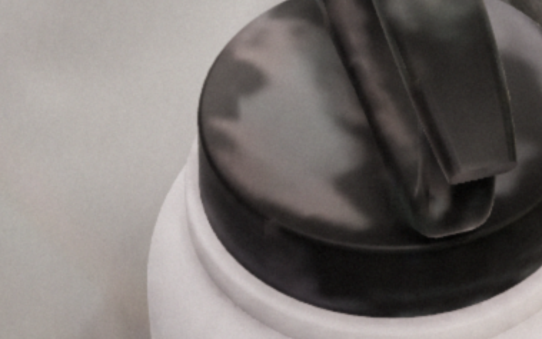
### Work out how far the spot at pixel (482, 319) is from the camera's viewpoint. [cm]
48.6 cm.

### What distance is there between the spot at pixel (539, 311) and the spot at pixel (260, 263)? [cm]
5.0 cm.

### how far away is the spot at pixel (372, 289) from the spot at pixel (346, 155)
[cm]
2.4 cm.

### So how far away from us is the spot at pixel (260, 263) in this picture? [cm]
48.9 cm.

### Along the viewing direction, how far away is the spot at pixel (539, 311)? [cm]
49.7 cm.

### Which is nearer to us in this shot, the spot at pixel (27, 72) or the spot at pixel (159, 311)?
The spot at pixel (159, 311).

